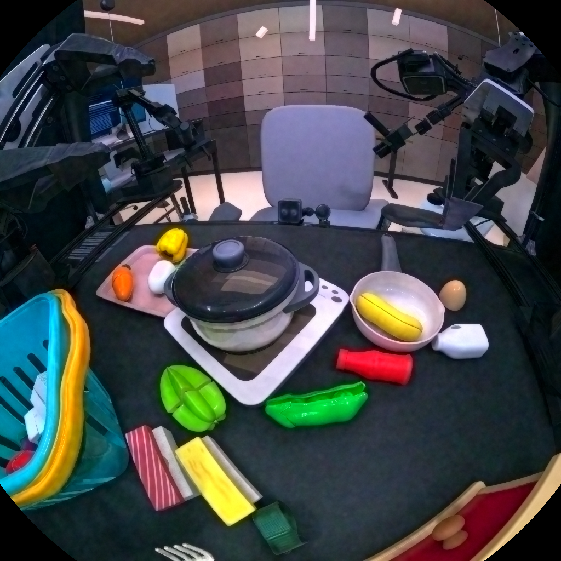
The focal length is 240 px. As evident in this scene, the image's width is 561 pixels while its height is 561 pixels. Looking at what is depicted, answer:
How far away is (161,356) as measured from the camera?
0.252 meters

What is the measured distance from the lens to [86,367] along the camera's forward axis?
4.35 inches

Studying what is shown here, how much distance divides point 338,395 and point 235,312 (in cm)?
11.5

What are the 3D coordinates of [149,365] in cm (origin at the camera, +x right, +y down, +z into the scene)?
(-15.6, 10.1, 24.2)

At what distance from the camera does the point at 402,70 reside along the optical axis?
0.141 m

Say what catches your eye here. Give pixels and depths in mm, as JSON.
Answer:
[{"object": "dark pot lid", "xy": [220, 281], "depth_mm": 184}, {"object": "red toy", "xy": [359, 365], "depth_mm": 212}, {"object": "teal basket", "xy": [93, 461], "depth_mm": 98}, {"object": "yellow block", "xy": [221, 486], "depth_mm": 126}, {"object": "yellow toy food", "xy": [411, 327], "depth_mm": 226}, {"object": "red striped block", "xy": [166, 492], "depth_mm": 117}]

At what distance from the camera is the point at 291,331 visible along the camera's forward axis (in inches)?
9.17

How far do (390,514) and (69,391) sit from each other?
0.250m

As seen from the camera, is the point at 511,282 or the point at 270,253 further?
the point at 511,282

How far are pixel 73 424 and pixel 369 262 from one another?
398 mm

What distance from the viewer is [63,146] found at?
66 millimetres

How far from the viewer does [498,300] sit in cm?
27.8

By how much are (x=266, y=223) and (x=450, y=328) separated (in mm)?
381

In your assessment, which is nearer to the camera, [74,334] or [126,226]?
[74,334]

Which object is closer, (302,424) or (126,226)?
(302,424)

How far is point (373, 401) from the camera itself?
20.2 cm

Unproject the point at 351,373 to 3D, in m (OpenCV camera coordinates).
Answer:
(0.074, 0.097, 0.228)

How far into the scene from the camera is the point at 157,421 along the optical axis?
0.627ft
